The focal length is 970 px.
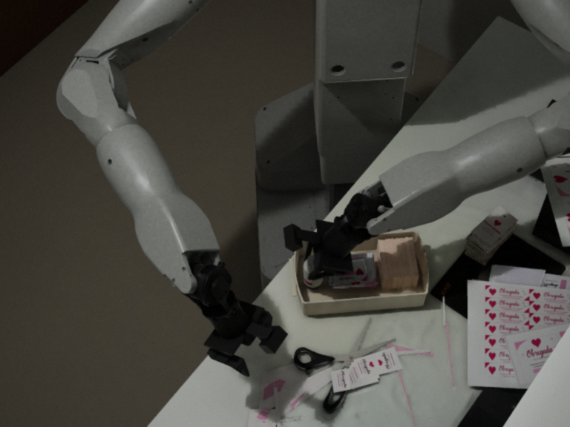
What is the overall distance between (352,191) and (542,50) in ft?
1.970

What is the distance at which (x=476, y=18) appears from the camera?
3014 millimetres

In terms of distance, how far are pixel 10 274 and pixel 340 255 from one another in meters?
1.387

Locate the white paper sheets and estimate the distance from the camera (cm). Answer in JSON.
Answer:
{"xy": [526, 278], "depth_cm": 191.7}

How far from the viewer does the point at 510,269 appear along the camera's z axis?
1.928 metres

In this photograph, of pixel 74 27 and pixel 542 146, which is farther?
pixel 74 27

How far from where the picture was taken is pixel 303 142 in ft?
8.364

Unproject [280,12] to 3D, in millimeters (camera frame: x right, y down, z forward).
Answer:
(-17, -696, 3368)

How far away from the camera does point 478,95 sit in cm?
220.5

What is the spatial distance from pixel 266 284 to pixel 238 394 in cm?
76.7

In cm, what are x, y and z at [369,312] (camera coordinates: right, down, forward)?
(16.7, 19.6, 192.3)

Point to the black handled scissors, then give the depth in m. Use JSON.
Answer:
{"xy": [317, 362], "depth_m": 1.856}

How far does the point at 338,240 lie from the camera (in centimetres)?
177.1

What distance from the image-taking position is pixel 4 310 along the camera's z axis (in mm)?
2782

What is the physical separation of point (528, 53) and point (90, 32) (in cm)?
165.6

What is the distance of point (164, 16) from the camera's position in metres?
1.729

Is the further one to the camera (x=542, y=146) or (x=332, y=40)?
(x=332, y=40)

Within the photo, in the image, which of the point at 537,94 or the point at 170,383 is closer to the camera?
the point at 537,94

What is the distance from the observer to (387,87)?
2.062 metres
